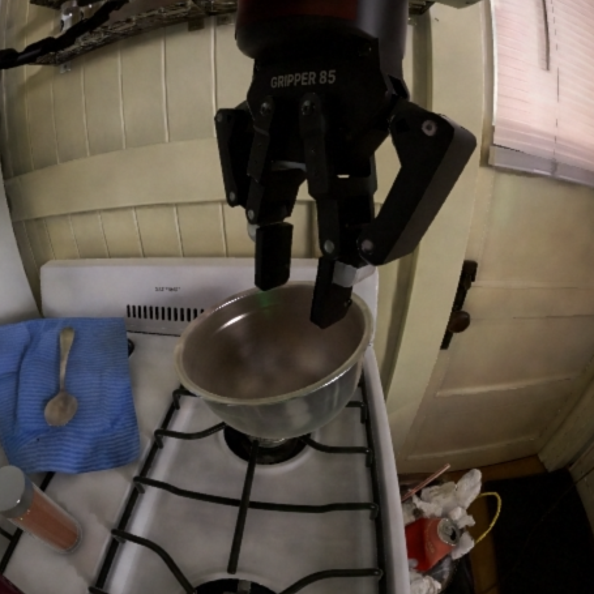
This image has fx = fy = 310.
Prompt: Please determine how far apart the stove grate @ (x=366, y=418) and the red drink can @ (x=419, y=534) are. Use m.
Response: 0.313 metres.

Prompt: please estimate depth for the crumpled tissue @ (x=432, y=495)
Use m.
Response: 0.441 metres.

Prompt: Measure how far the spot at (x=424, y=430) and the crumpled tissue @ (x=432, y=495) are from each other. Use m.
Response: 0.530 metres.

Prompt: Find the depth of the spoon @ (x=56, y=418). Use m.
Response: 0.242 metres.

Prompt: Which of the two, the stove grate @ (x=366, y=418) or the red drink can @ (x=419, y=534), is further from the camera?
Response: The red drink can.

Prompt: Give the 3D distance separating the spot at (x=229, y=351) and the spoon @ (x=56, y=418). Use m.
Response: 0.212 metres.

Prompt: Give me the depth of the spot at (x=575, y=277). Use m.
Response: 0.611 metres.

